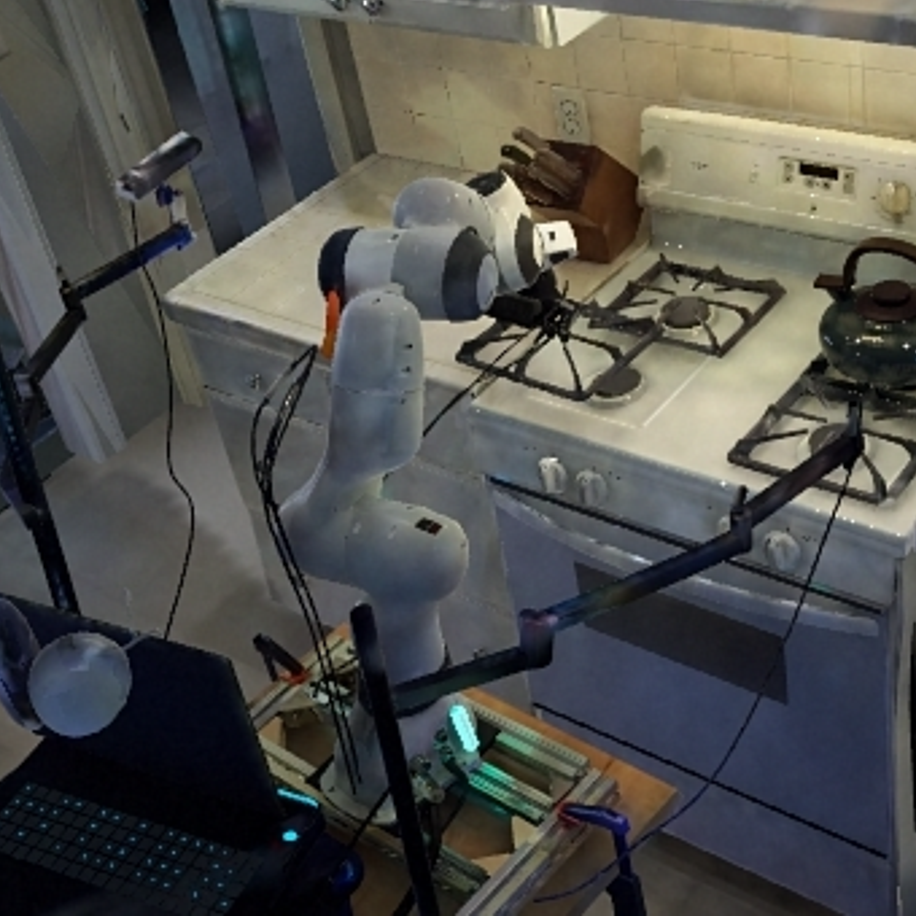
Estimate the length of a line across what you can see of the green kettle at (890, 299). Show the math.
True size ≈ 21.6 cm
Edges: (885, 237), (898, 385)
Size in the image = sqrt((898 - 885)^2 + (385 - 237)^2) = 149 px
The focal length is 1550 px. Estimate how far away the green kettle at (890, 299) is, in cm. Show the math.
Depth = focal length * true size / size in the image = 1550 * 21.6 / 149 = 224.7 cm
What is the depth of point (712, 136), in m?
2.605
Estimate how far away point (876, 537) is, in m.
2.090
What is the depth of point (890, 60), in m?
2.448
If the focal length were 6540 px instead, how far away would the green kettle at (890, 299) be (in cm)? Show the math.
Depth = focal length * true size / size in the image = 6540 * 21.6 / 149 = 948.1 cm
